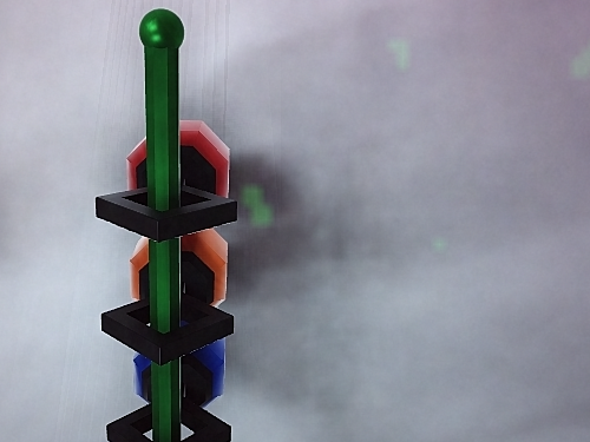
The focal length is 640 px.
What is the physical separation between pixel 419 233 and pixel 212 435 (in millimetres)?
62

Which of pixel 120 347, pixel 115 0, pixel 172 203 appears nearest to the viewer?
pixel 172 203

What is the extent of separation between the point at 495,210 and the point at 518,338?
0.03 m

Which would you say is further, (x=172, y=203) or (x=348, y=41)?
(x=348, y=41)

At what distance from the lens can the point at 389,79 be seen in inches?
4.89

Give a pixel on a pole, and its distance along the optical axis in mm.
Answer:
(165, 157), 79 mm

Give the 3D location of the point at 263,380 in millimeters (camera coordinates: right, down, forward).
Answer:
(-7, 36, 142)

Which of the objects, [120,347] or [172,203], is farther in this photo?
[120,347]

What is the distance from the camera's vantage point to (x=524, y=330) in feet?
0.47

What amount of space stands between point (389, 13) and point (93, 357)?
9.3 centimetres

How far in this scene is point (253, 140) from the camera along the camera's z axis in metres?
0.13

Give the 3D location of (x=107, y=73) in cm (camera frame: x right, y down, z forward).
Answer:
(-3.5, -2.8, 12.0)

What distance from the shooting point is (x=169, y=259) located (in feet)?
0.27

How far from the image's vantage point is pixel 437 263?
5.37 inches

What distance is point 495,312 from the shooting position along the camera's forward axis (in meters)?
0.14

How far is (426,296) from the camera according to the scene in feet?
0.46

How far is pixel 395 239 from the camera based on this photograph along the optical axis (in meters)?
0.13

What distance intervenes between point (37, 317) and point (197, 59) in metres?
0.06
